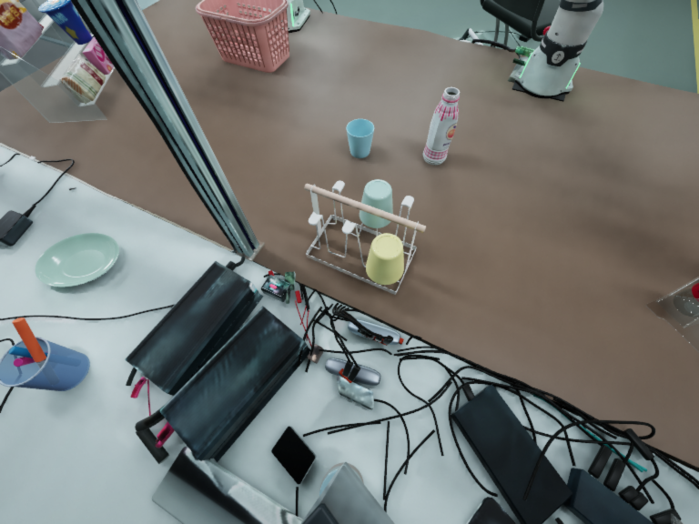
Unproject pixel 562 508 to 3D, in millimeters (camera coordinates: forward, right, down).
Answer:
(494, 343, 397)

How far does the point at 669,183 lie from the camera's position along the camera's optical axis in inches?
32.37

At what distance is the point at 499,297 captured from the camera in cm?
67.2

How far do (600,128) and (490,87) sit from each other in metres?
0.36

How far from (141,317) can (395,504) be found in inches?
24.46

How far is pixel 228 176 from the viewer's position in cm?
87.3

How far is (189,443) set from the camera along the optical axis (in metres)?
0.50

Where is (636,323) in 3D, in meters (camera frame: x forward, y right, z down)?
(0.636, 0.596, 0.128)

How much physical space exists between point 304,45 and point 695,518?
1.64 metres

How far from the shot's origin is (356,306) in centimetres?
66.9

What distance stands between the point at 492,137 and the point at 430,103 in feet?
0.79

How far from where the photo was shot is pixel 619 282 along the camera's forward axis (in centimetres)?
68.3

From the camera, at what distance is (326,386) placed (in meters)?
0.59

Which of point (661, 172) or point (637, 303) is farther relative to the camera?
point (661, 172)

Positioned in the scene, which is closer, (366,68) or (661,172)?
(661,172)

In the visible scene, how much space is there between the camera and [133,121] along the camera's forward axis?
1006 mm

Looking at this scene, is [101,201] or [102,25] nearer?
[102,25]
